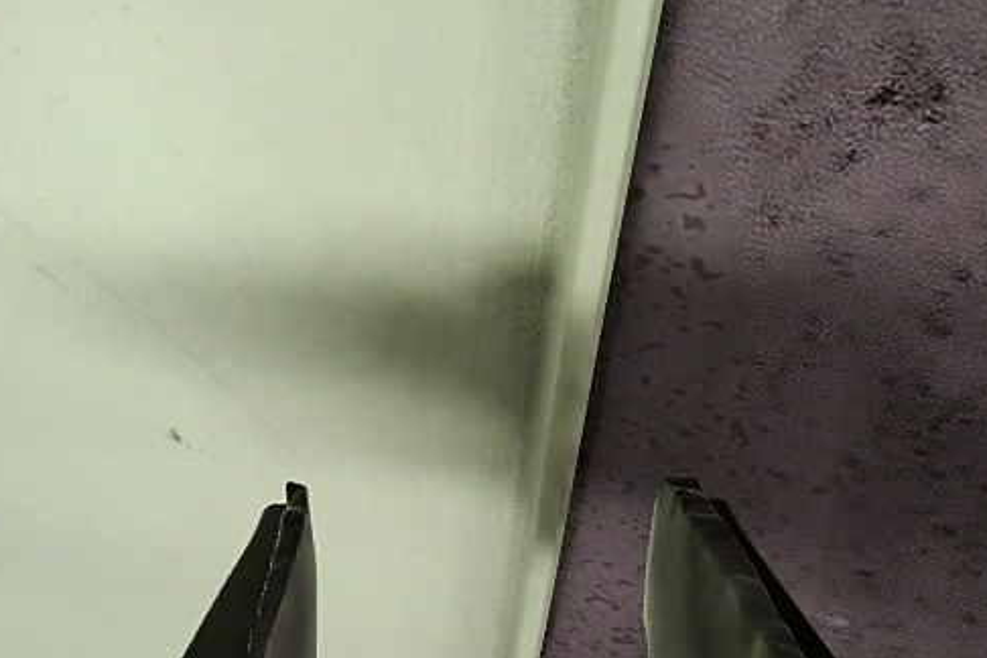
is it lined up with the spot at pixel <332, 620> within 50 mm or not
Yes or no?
No

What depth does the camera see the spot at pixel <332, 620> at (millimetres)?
269 mm

